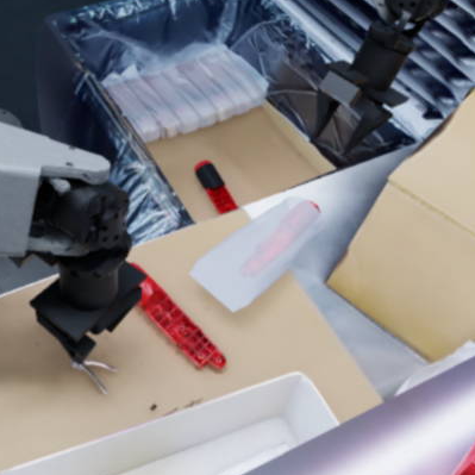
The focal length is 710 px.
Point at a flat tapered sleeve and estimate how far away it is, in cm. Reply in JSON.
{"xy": [260, 256], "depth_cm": 87.9}
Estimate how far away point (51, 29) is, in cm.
128.3
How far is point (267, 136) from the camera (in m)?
1.464
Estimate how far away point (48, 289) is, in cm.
70.8
